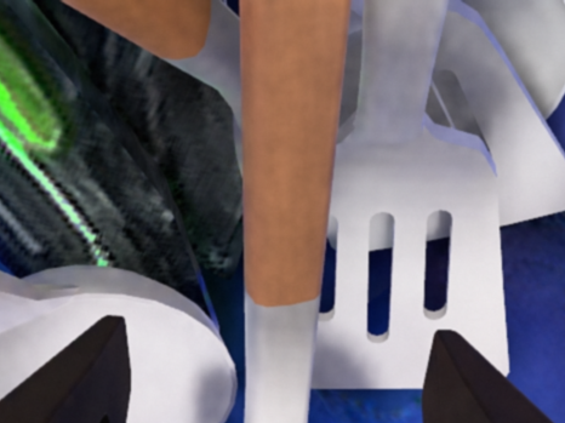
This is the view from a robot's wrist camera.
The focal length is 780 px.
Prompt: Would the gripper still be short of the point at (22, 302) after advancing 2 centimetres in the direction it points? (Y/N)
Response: Y

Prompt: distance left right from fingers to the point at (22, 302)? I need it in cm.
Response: 5.3 centimetres to the left.

